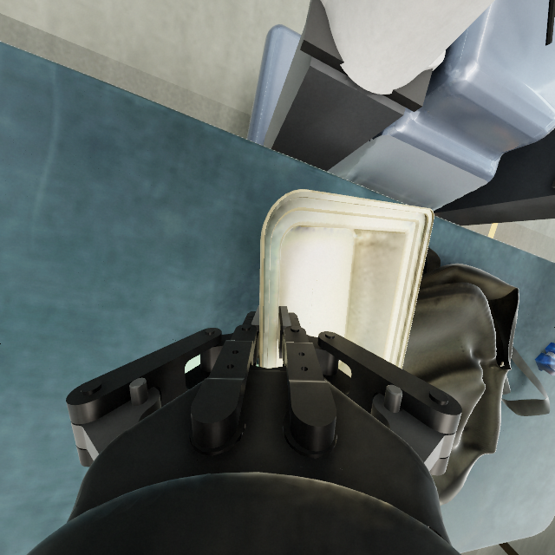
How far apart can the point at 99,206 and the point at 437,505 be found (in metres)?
0.291

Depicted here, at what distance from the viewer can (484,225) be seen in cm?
133.7

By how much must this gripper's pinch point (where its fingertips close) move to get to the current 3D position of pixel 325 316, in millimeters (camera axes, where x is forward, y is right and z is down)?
(35, 49, 3)

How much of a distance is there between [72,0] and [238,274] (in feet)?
4.113

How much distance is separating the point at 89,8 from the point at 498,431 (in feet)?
5.470

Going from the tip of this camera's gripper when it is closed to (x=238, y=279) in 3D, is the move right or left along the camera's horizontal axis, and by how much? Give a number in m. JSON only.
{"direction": "left", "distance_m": 0.045}

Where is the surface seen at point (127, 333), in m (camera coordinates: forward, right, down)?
(0.224, -0.169, 0.063)

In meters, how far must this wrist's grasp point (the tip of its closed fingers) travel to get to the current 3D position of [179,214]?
0.161

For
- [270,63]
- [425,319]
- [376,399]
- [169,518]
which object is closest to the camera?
[169,518]

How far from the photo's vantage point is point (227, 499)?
2.0 cm

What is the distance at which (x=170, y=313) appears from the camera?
0.761 ft

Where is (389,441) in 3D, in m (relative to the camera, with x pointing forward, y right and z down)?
(0.053, 0.030, 0.044)

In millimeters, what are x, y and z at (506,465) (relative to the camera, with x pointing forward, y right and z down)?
(472, 545, 446)

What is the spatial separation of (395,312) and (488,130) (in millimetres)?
384

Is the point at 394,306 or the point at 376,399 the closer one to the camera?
the point at 376,399

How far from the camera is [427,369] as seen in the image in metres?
0.315

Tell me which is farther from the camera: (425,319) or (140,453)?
(425,319)

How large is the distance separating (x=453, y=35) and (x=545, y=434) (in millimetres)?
851

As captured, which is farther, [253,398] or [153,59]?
[153,59]

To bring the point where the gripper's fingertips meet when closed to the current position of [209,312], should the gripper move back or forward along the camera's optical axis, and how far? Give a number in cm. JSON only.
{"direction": "forward", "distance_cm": 9.4}

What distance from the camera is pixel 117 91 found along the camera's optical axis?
189mm

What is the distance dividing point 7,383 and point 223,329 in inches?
8.61

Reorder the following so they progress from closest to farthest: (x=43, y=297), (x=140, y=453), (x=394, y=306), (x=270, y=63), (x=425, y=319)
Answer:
1. (x=140, y=453)
2. (x=394, y=306)
3. (x=43, y=297)
4. (x=425, y=319)
5. (x=270, y=63)

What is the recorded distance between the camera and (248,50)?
0.844m

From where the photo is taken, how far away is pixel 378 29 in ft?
0.630

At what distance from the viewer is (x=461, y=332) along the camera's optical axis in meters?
0.307

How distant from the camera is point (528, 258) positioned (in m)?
0.372
